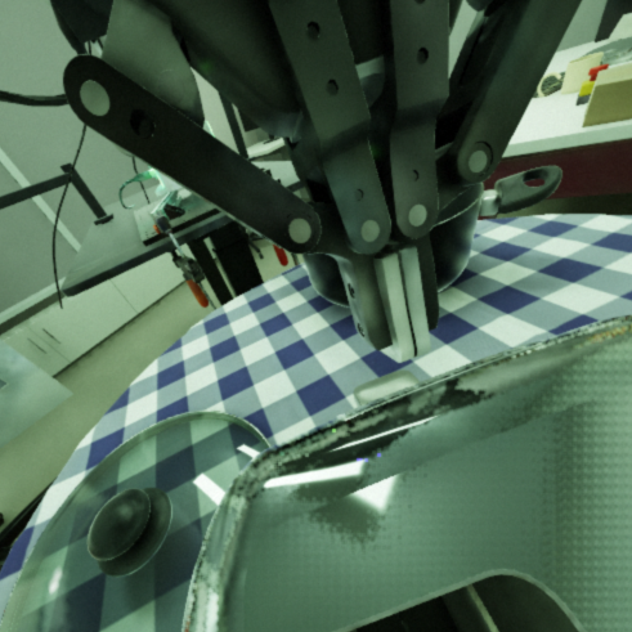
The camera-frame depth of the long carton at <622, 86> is 29 inches.
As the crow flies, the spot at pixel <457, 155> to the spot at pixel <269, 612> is 4 inches.
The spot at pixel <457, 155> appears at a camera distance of 3 inches.
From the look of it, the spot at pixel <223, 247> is 25 inches from the camera.
